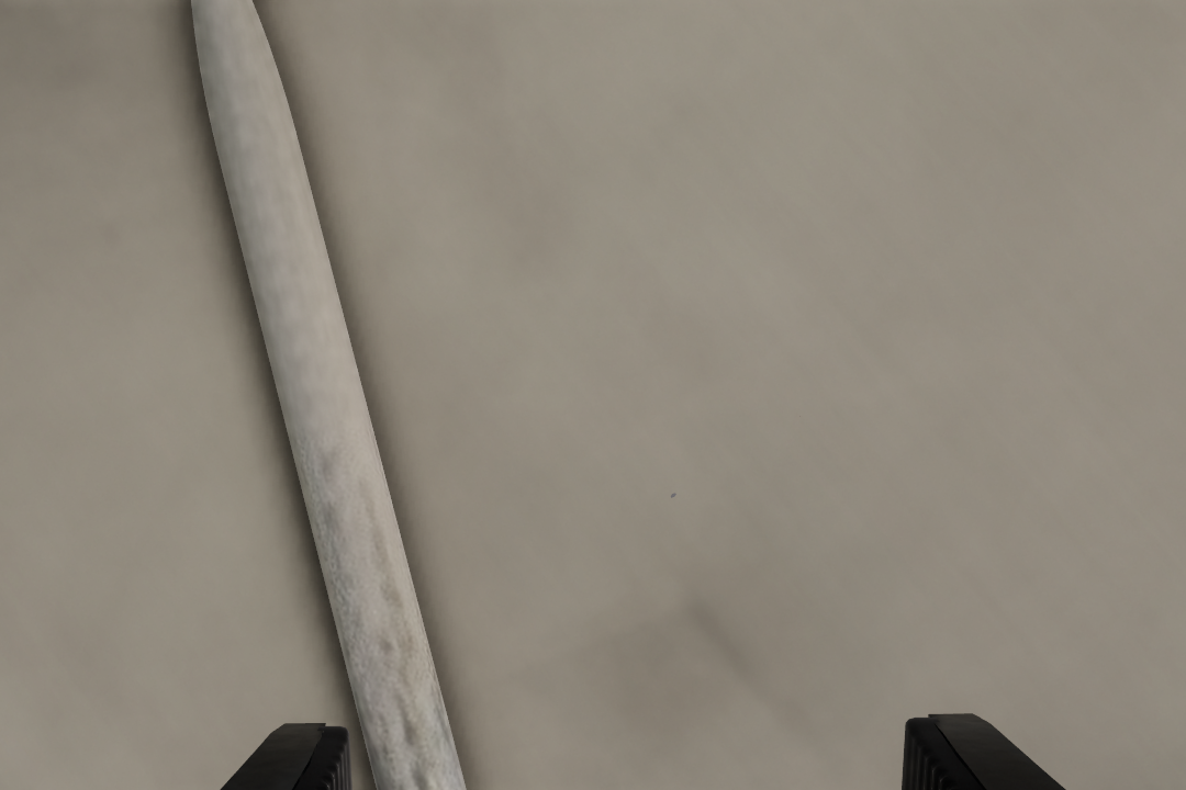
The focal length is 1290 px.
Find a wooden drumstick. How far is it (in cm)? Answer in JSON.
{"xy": [227, 31], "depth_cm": 22.6}
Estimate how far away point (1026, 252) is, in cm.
23.1
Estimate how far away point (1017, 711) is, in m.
0.222
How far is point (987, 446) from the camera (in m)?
0.227
